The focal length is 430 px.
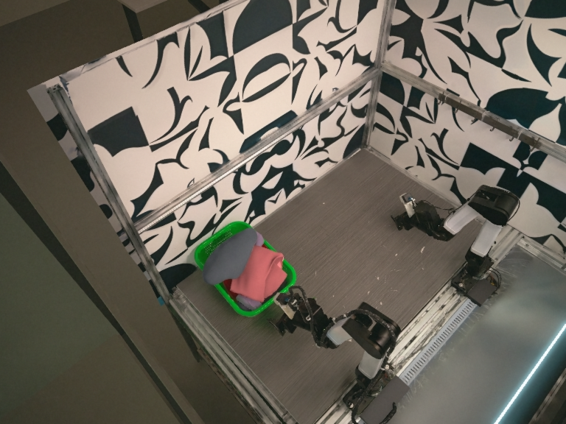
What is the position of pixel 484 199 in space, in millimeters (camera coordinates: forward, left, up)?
(1362, -639, 39)

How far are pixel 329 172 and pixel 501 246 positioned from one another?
79.2 centimetres

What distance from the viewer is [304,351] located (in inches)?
59.10

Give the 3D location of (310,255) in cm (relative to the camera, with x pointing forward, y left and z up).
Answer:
(174.2, -11.2, -17.5)

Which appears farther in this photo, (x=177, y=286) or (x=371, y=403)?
(x=177, y=286)

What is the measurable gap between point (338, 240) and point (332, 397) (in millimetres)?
621

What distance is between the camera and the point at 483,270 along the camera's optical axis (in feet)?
5.192

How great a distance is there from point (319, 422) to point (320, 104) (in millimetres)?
1142

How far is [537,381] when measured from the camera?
1.764 ft

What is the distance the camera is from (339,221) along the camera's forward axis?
184.3cm

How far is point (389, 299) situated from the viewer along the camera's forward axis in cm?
161.2

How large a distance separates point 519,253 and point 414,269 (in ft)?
1.419

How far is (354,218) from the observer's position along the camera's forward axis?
1.848 m

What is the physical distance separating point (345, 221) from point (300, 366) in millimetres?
647

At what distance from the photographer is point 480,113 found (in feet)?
5.119

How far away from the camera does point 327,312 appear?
1588mm

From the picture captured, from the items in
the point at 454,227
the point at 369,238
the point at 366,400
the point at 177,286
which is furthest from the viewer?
the point at 369,238

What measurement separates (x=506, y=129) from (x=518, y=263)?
1.780ft

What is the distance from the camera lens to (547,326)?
5.021 ft

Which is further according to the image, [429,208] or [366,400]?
[429,208]

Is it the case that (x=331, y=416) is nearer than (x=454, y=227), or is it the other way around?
(x=331, y=416)

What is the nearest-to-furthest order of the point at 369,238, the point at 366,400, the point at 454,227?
1. the point at 366,400
2. the point at 454,227
3. the point at 369,238

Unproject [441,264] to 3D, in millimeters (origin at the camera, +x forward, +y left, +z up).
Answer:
(1699, -625, -208)
